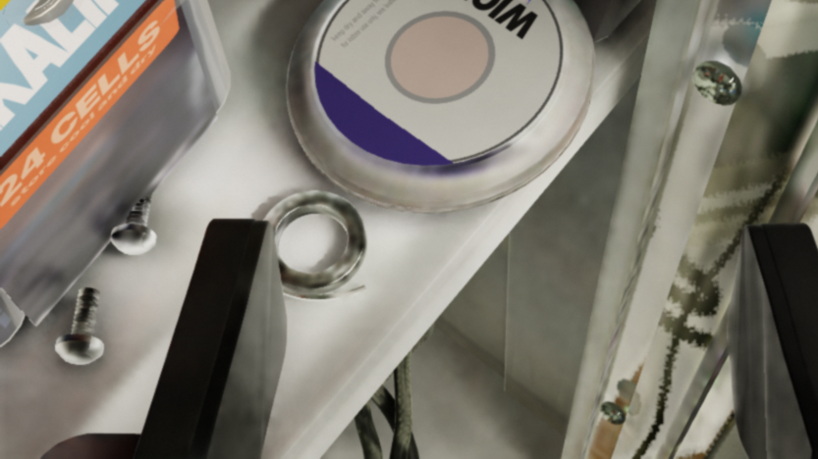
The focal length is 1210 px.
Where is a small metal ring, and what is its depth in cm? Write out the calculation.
Position in the image: (293, 207)
Edges: (305, 191), (334, 300)
Apparent span = sqrt((334 - 305)**2 + (300 - 191)**2) = 113 px
Physical span ~ 1.7 cm
Depth = focal length * physical span / apparent span = 1210 * 1.7 / 113 = 18.2 cm
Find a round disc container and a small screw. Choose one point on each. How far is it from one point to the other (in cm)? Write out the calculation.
Round disc container: pixel (503, 73), depth ~ 17.8 cm
Small screw: pixel (69, 350), depth ~ 16.6 cm
Difference in the image plane ~ 7.1 cm
Depth difference = 17.8 - 16.6 = 1.2 cm
Straight-line distance = sqrt(difference in the image plane**2 + depth difference**2) = sqrt(7.1**2 + 1.2**2) = 7.2 cm
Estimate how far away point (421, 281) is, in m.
0.177
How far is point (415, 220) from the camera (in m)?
0.181
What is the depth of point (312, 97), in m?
0.177
